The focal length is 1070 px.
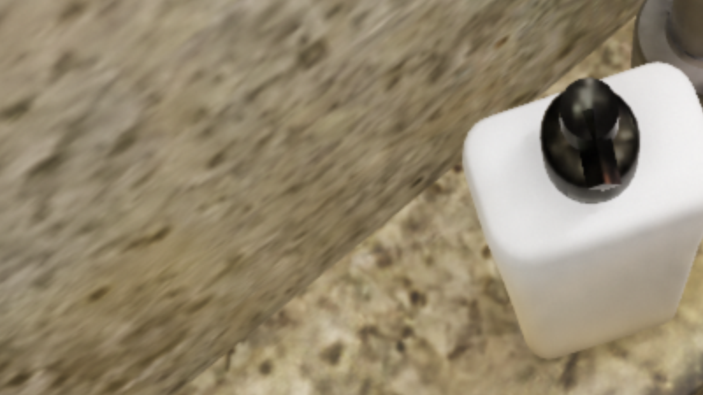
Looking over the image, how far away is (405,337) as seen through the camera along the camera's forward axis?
43.6 cm

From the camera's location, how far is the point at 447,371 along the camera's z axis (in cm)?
42.9

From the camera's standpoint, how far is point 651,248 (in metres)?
0.280

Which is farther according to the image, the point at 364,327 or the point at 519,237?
the point at 364,327

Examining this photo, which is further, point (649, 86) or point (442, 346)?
point (442, 346)

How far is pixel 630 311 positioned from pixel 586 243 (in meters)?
0.117

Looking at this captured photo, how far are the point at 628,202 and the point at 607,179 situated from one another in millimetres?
30

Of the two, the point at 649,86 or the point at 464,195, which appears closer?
the point at 649,86

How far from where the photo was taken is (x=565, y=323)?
354 millimetres

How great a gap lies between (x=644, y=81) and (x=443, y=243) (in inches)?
7.58

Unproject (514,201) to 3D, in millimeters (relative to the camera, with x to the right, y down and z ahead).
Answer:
(40, 1, 259)

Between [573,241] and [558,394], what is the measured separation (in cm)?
17.4

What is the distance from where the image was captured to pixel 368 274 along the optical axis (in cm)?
44.7

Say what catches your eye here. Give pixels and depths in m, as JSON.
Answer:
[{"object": "white soap bottle", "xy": [563, 278], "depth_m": 0.285}]

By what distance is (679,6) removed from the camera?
0.315 metres

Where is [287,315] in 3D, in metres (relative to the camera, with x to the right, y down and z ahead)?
(-0.027, 0.049, 0.450)

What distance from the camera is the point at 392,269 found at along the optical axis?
445mm

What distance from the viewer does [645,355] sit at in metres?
0.413
